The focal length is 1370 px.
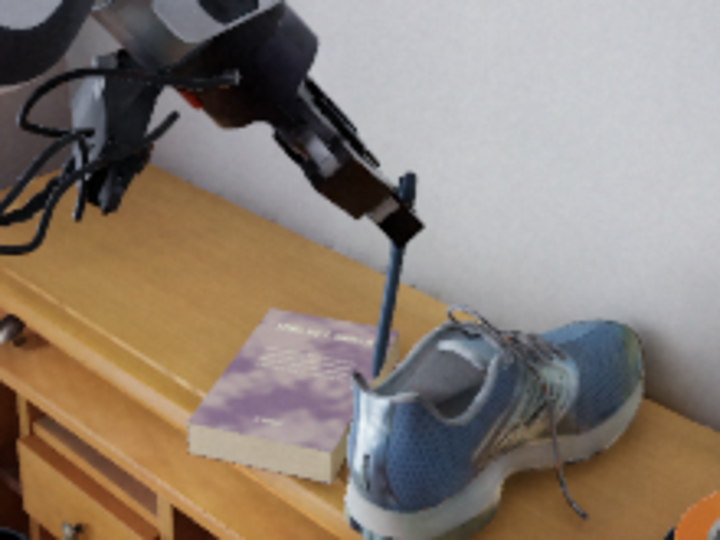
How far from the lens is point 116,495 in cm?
121.4

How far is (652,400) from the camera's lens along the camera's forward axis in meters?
1.039

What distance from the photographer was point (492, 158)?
1.070m

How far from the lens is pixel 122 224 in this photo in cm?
127.2

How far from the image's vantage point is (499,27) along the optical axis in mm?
1021

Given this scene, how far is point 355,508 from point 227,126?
0.280 metres

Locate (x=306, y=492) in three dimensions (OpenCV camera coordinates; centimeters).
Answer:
(-3.8, 15.0, 93.8)

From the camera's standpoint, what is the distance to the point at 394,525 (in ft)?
2.834

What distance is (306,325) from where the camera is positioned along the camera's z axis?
106.3 cm

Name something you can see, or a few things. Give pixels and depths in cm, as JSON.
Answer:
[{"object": "small drawer", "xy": [96, 528], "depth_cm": 122.4}]

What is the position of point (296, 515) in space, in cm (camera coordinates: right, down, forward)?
(-4.7, 17.4, 98.7)

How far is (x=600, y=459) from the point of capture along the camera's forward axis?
0.963 metres
